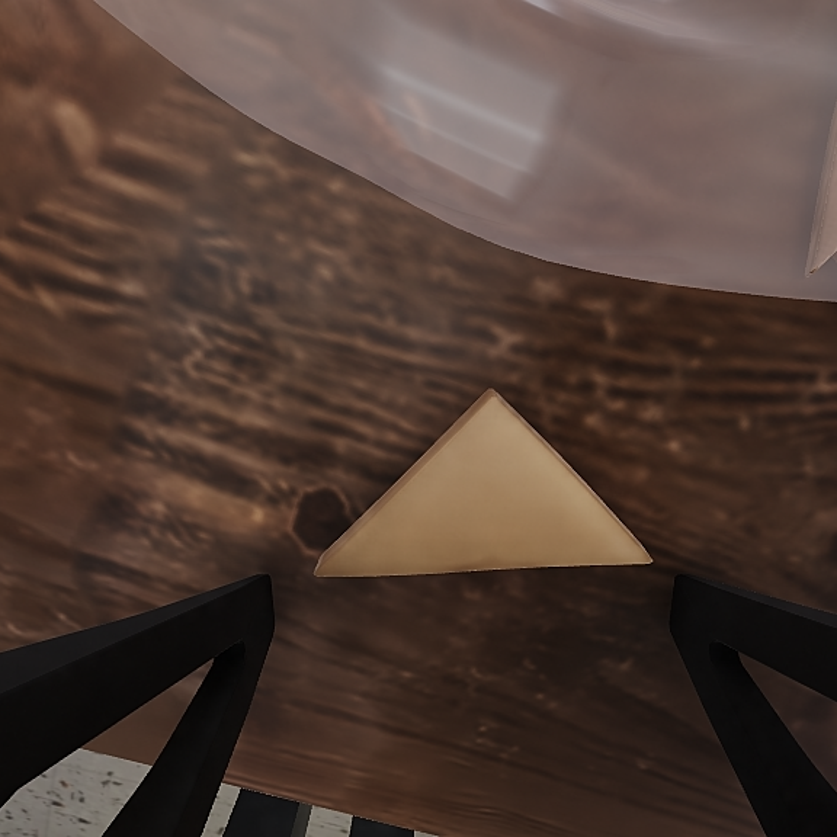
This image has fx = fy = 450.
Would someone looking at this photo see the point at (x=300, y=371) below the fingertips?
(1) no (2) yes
(1) no
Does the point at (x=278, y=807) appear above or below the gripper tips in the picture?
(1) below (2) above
(1) below
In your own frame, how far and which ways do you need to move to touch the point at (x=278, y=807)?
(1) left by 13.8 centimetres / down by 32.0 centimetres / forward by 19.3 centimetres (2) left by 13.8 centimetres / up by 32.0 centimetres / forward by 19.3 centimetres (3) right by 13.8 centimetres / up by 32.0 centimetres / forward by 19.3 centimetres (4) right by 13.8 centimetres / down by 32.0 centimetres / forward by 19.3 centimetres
(1) left by 13.8 centimetres / down by 32.0 centimetres / forward by 19.3 centimetres
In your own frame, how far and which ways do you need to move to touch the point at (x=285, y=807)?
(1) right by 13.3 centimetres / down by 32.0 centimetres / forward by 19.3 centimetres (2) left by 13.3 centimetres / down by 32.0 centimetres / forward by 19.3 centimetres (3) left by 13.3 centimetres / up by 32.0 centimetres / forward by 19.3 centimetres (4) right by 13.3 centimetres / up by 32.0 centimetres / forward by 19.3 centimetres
(2) left by 13.3 centimetres / down by 32.0 centimetres / forward by 19.3 centimetres
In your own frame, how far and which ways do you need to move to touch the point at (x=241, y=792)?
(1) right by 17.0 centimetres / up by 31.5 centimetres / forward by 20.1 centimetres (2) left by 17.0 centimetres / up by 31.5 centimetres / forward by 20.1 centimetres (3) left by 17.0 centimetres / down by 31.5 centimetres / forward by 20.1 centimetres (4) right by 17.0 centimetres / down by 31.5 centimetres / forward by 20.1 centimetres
(3) left by 17.0 centimetres / down by 31.5 centimetres / forward by 20.1 centimetres
